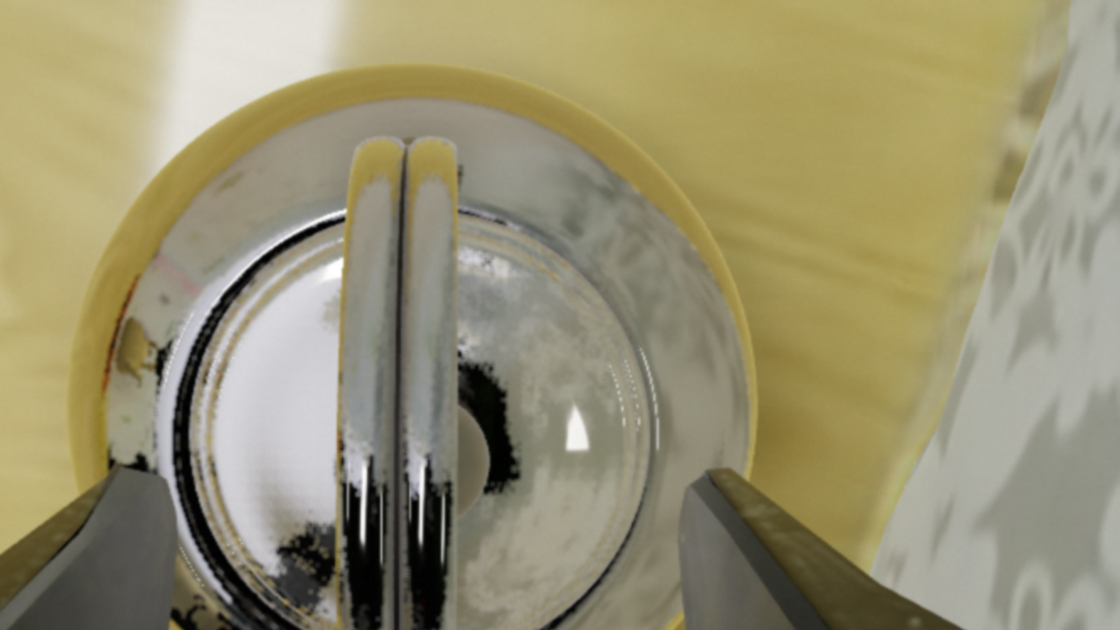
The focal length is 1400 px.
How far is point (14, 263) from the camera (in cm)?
31.1
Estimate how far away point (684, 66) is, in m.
0.308
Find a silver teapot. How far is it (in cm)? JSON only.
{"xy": [391, 415], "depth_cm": 16.2}
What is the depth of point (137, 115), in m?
0.307
